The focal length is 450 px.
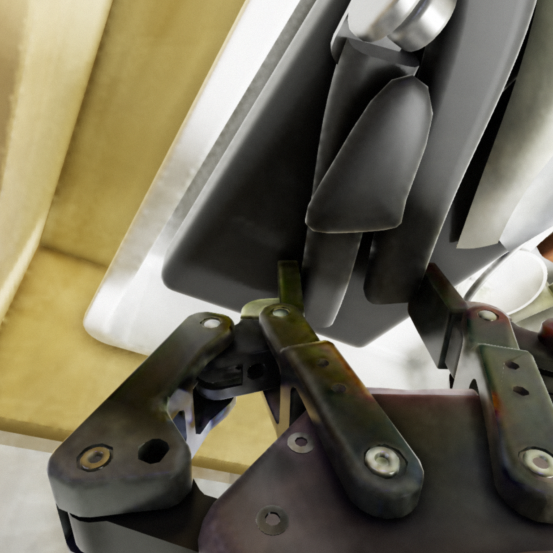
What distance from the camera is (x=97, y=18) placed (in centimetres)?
10.9

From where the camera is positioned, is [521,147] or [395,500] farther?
[521,147]

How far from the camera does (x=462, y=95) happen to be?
10.1 centimetres

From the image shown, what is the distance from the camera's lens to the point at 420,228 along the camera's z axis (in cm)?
13.4

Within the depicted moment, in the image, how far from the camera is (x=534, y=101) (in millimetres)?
107

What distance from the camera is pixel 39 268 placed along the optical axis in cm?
19.1

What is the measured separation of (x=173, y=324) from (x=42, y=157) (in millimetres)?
100

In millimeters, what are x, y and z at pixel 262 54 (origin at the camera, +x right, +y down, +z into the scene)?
(-3, -46, 92)

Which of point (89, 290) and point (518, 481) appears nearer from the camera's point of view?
point (518, 481)

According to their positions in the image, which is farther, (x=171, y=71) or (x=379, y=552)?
(x=171, y=71)

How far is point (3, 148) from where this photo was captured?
0.231 feet

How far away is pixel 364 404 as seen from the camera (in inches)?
3.28

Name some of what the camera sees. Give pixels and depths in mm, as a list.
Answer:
- can opener (417, 134): 101 mm

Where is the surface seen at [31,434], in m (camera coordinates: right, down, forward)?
(-0.091, 0.059, 0.166)

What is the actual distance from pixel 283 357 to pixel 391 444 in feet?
0.114

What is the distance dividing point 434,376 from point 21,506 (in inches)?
8.07

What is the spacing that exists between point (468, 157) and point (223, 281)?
9.6cm

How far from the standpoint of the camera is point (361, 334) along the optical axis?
208 millimetres
